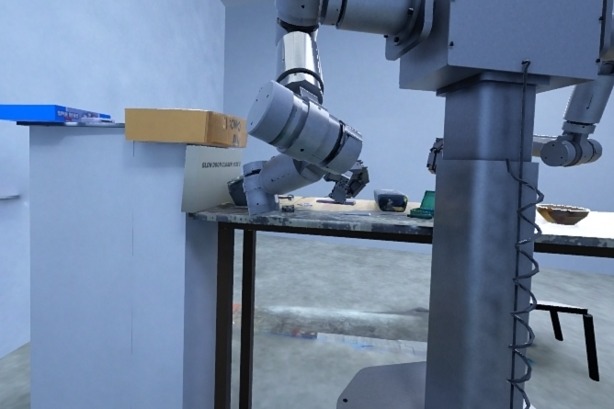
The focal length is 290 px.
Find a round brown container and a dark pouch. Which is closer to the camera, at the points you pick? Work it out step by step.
Round brown container: pixel (562, 214), depth ~ 79.3 cm
Dark pouch: pixel (389, 204), depth ~ 93.5 cm
Depths: 79.3 < 93.5
Answer: round brown container
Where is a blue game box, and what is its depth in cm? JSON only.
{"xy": [12, 115], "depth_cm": 88.9}
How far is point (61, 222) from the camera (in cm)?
94.7
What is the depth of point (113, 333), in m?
0.927
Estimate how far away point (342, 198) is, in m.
0.705
